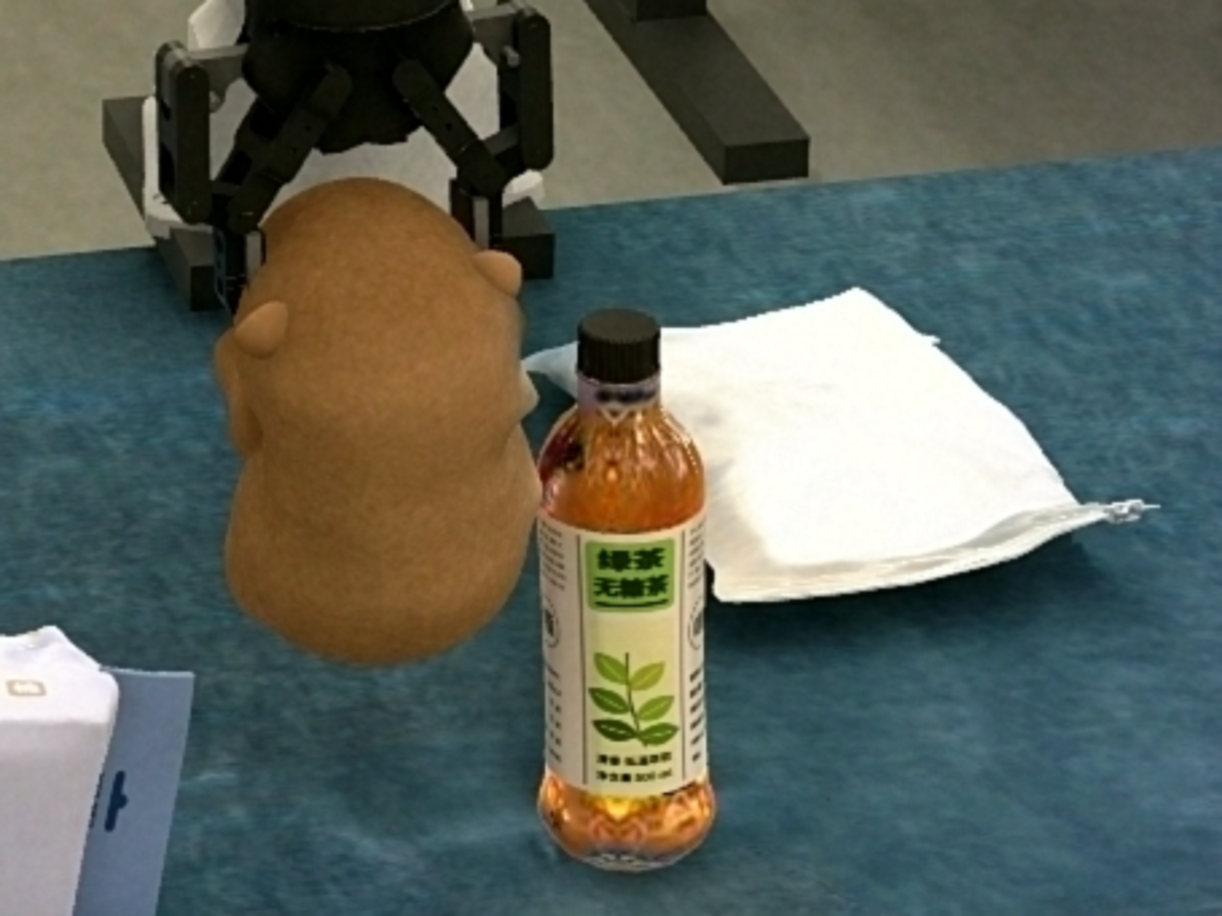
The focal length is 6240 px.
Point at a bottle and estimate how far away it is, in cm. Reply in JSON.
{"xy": [611, 460], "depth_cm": 230.1}
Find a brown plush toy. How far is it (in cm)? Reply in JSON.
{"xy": [363, 339], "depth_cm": 215.1}
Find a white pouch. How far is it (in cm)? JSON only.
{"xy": [833, 412], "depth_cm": 263.4}
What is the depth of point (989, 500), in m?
2.60
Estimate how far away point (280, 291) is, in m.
2.16
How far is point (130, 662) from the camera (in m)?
2.52
